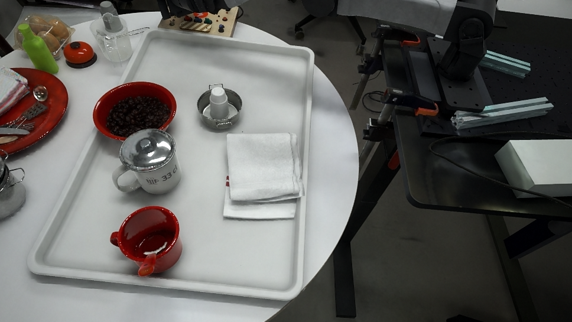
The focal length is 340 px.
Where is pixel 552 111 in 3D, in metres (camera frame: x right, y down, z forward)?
(0.521, -0.096, 0.667)

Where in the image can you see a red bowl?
(149, 90)

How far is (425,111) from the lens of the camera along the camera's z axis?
62.2 cm

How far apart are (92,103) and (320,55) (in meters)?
1.568

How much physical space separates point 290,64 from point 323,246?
0.503m

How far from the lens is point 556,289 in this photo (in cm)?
140.2

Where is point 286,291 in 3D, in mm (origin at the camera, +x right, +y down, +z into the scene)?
(0, 212, 553)

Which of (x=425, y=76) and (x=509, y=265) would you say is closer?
(x=425, y=76)

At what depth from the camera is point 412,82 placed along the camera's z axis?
676 millimetres

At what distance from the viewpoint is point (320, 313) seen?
4.129ft

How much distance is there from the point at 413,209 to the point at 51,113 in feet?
4.582

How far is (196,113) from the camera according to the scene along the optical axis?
2.556 feet

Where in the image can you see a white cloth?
(248, 185)

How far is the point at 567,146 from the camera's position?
574 millimetres

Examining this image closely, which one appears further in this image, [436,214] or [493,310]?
[436,214]

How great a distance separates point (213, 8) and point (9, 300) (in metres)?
0.649

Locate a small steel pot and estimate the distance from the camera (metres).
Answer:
(201, 104), 0.769 metres

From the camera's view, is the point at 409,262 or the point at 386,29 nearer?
the point at 386,29

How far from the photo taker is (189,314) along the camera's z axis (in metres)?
0.547

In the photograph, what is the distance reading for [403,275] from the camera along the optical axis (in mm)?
1370
